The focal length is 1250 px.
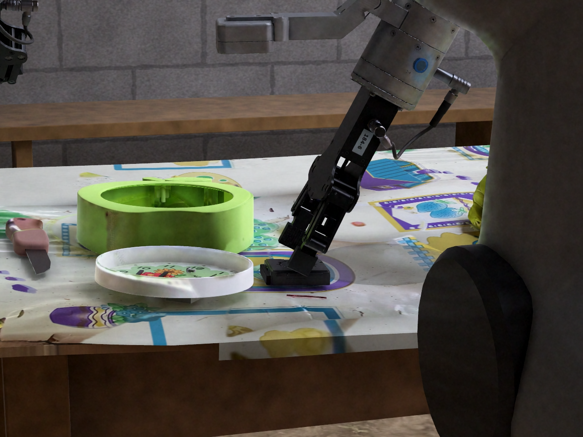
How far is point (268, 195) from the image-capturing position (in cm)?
131.3

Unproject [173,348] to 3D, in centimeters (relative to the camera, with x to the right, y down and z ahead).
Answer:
(-7.9, 8.7, 84.1)

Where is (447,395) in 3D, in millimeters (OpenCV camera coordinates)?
(72, 82, 579)

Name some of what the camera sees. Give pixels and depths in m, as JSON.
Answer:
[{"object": "pink handled knife", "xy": [26, 232], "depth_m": 1.070}]

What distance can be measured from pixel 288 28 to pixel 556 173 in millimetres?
452

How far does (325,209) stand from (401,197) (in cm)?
33.1

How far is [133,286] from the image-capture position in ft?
2.931

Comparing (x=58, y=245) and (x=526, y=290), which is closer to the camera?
(x=526, y=290)

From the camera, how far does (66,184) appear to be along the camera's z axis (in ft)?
4.358

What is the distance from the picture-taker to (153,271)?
38.03 inches

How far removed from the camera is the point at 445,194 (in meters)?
1.279

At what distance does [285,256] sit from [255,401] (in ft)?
0.644

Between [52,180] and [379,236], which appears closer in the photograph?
[379,236]

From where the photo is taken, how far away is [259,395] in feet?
3.016

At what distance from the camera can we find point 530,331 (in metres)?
0.523

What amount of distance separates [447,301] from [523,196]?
66mm

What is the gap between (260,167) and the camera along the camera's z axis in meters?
1.420

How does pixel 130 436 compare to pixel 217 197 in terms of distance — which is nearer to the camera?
pixel 130 436
